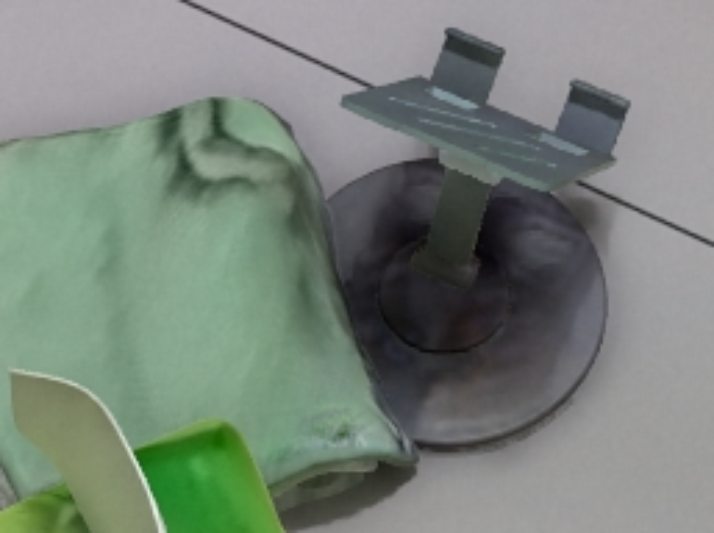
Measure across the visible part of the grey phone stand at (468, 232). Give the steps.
Actual size ≈ 10.3 cm
Endpoints: (446, 449), (489, 42)
Size in pixels = √((489 − 446)² + (449 − 42)²) = 409 px
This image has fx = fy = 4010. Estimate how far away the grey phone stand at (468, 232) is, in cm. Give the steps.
Distance from the camera = focal length × actual size / size in pixels = 4010 × 10.3 / 409 = 101.0 cm
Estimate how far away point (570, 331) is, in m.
1.007
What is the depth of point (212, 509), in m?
0.899
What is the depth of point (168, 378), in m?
0.978
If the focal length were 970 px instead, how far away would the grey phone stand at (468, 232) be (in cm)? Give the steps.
Distance from the camera = focal length × actual size / size in pixels = 970 × 10.3 / 409 = 24.4 cm
